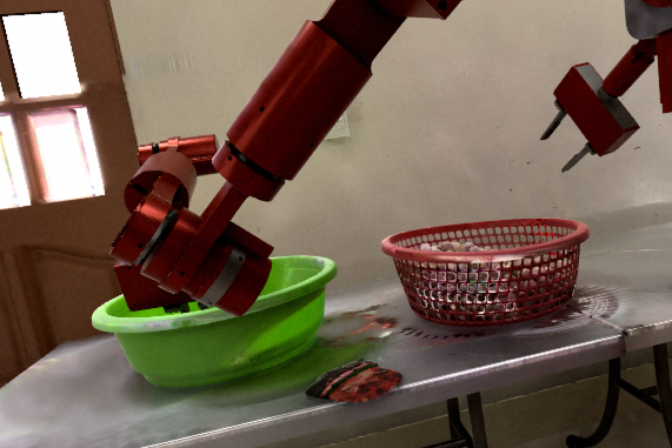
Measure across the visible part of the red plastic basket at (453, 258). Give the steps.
Physical span: about 33.4 cm
Opposite edges: (401, 281), (579, 266)
Span in pixels = sqrt((579 - 401)^2 + (281 - 266)^2) = 179 px
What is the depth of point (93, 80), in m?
1.102
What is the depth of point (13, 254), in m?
1.106
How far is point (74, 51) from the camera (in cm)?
108.8
